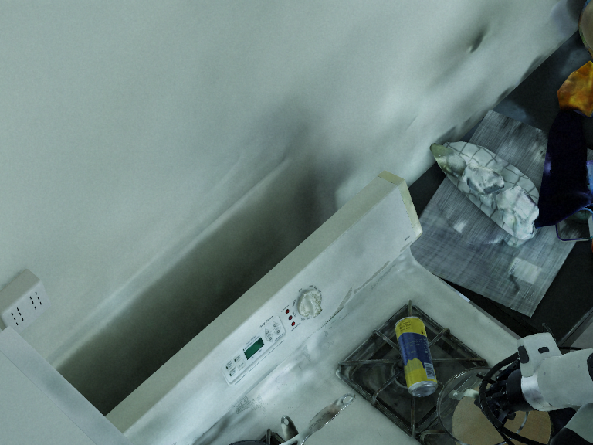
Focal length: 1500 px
1. Estimate how far pixel x=496, y=190 lies from pixel x=587, y=194 in the physical scene. Report lengths in feet.
0.7 ft
2. Is pixel x=587, y=194 farther from the camera than pixel x=325, y=11? Reply YES or NO.
YES
3. Less than 7 ft from the camera: is that where pixel x=143, y=363 is? Reply YES or NO.
NO
4. Say how much deeper the crumpled white cloth at x=513, y=211 sits than pixel x=240, y=339. Report lengths in feet.
1.7 ft
5. For this image, determine the depth of pixel x=408, y=414. Report lengths in feet.
9.5 ft
6. Estimate depth: pixel x=496, y=190. Report lengths in feet.
10.7 ft
